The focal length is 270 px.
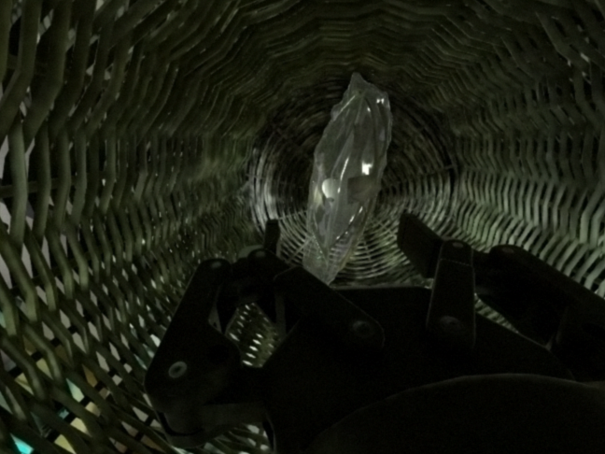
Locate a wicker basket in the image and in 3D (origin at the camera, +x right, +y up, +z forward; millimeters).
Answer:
(240, 67), at (-29, 73, 120)

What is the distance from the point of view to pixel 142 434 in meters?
0.107

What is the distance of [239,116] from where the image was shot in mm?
165

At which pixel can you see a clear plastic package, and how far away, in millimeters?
[335, 211], 190 millimeters

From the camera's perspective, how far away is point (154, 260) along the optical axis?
13.5cm

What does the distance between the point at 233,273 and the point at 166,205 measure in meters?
0.055

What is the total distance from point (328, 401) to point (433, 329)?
0.035 m

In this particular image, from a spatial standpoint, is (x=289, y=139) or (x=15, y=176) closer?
(x=15, y=176)

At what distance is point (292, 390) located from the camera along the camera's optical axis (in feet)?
0.212

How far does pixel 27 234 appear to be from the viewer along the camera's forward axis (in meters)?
0.074

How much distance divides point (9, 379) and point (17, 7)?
337mm

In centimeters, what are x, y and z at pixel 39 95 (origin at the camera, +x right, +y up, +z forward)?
(-6.3, 3.2, 6.1)

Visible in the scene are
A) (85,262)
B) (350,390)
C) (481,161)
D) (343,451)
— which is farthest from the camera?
(481,161)

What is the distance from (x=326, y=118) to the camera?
21.0cm

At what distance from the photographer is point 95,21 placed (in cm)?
6.3

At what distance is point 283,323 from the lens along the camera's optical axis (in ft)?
0.336

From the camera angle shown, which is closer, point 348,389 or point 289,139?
point 348,389

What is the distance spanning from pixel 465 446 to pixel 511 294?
0.118 m

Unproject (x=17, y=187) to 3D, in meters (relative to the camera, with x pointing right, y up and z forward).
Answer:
(-0.074, 0.010, 0.066)
